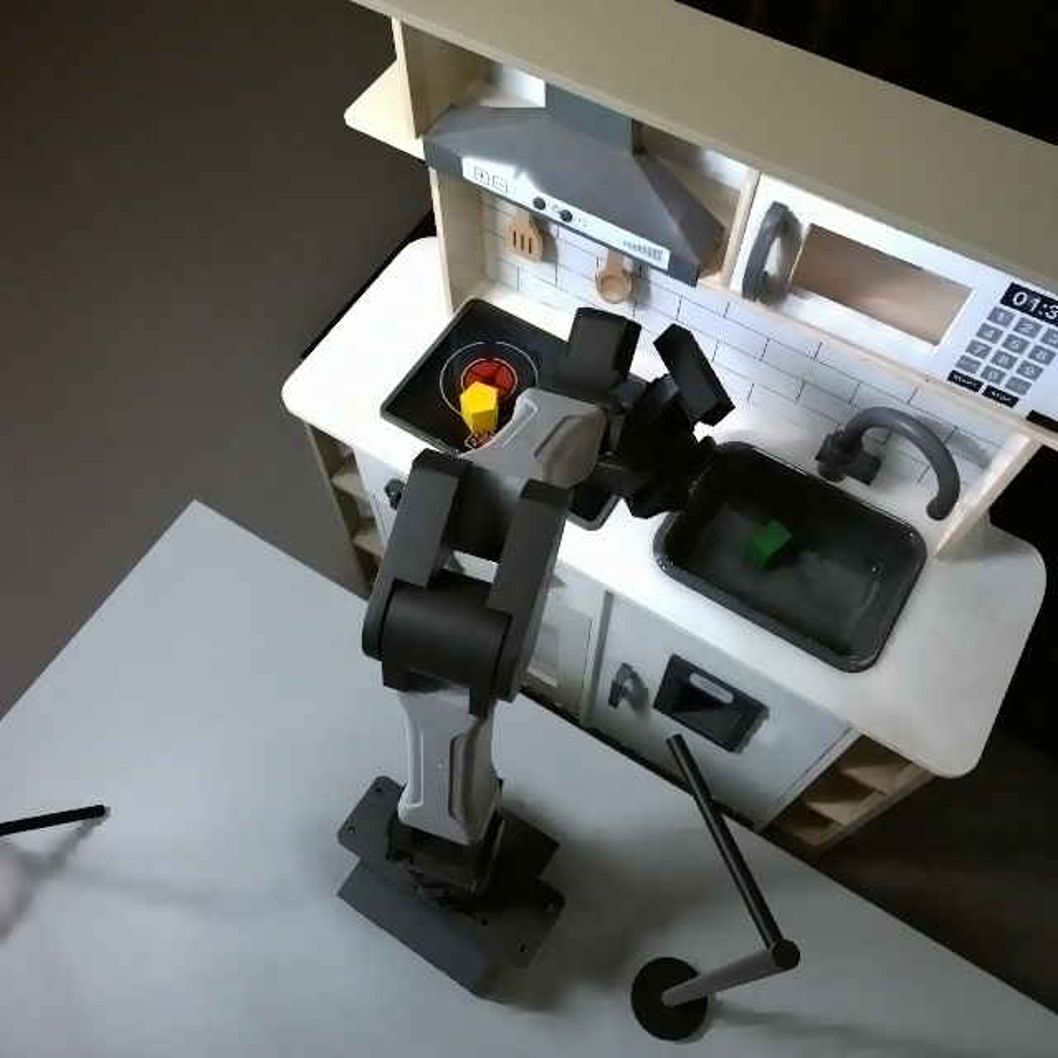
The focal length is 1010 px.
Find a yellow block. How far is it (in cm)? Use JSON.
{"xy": [486, 405], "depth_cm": 104.0}
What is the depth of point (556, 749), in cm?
103.7
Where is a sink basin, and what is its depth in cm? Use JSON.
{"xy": [819, 600], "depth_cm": 105.1}
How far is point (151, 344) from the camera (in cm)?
182.4
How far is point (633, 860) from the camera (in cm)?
98.8
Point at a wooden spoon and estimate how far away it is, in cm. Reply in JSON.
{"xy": [614, 283], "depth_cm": 102.2}
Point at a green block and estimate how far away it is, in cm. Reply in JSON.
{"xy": [774, 533], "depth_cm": 104.5}
